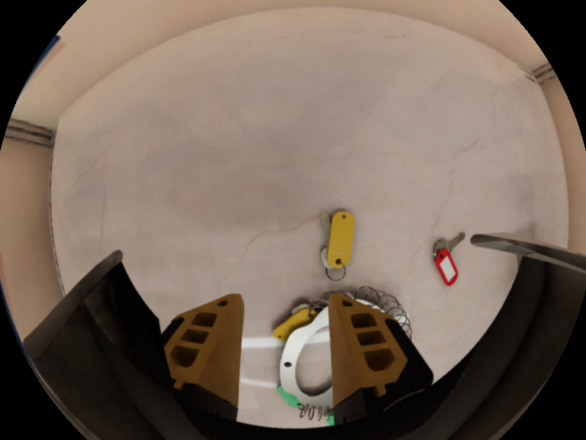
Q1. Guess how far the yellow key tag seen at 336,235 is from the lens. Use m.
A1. 0.179 meters

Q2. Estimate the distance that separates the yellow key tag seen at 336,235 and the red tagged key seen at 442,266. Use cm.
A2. 12.8 centimeters

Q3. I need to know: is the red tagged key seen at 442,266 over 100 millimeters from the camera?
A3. Yes

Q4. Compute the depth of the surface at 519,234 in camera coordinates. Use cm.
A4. 17.9 centimeters

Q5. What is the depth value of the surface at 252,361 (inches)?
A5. 7.6 inches

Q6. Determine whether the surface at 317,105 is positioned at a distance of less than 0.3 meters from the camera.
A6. Yes

